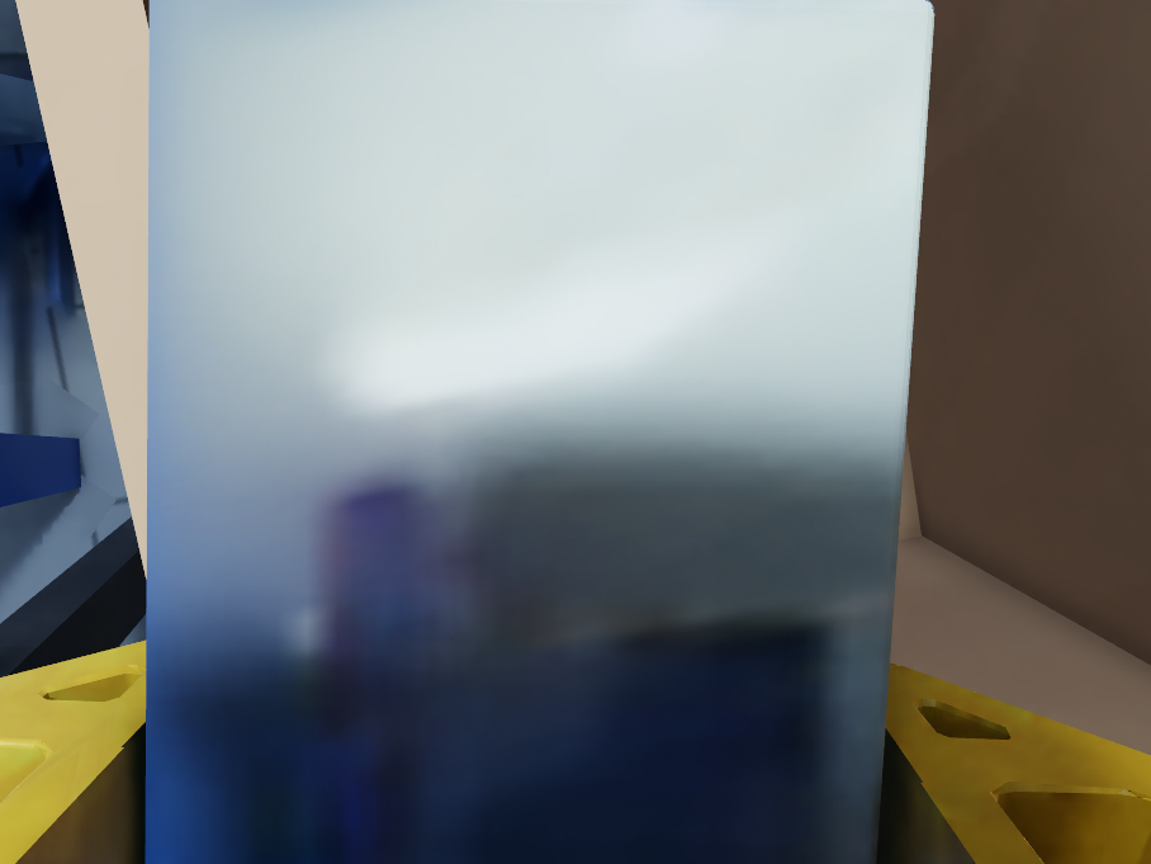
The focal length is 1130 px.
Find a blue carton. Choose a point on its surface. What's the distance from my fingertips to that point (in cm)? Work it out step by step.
Where the fingertips would meet: at (527, 694), depth ≈ 9.5 cm
Blue carton: at (564, 254), depth ≈ 6.8 cm
Ahead = object depth - fingertip depth = 6.8 - 9.5 = -2.7 cm
Right of the fingertips ≈ 0.3 cm
Down from the fingertips ≈ -3.4 cm
Straight-line distance = √(ahead² + right² + down²) = √((-2.7)² + 0.3² + (-3.4)²) = 4.4 cm
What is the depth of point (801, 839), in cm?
7.4
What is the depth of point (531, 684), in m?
0.072
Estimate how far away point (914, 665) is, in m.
0.298
